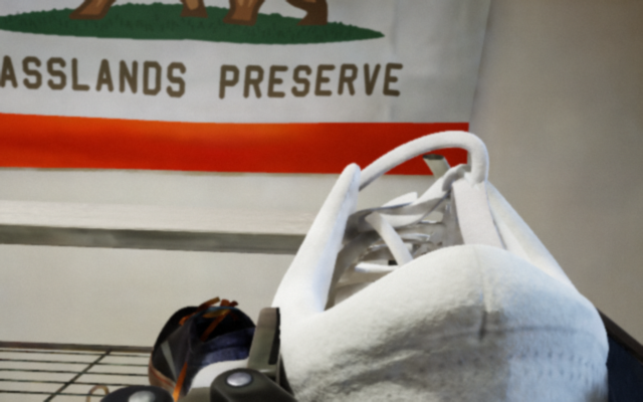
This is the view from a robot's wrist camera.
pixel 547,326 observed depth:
0.10 m.
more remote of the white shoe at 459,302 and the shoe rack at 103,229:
The shoe rack.
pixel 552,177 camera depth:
1.27 m.
